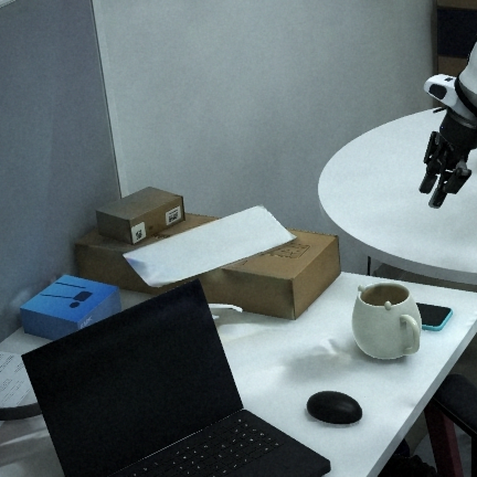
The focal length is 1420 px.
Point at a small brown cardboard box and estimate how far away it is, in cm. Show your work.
Pixel: (135, 226)
Edge pixels: (99, 233), (183, 196)
Size in pixels = sqrt((183 - 99)^2 + (233 - 196)^2) = 92 px
True size: about 16.7 cm
Depth = focal length * true size / size in pixels = 1420 * 16.7 / 92 = 257.8 cm
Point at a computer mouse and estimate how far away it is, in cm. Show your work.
Pixel: (325, 405)
Edge pixels: (307, 400), (363, 414)
Size in pixels = sqrt((363 - 307)^2 + (414 - 400)^2) = 58 px
True size: about 9.0 cm
Depth = focal length * true size / size in pixels = 1420 * 9.0 / 58 = 220.3 cm
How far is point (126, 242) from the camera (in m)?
2.561
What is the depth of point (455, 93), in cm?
234.9
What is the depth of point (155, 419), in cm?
207.9
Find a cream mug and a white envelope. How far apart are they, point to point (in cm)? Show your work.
Cream mug: pixel (374, 334), depth: about 225.7 cm
White envelope: pixel (154, 258), depth: about 246.6 cm
Gap in the image plane: about 40.0 cm
Depth gap = 246.6 - 225.7 = 20.9 cm
Straight-line distance = sqrt(gap in the image plane^2 + depth gap^2) = sqrt(40.0^2 + 20.9^2) = 45.1 cm
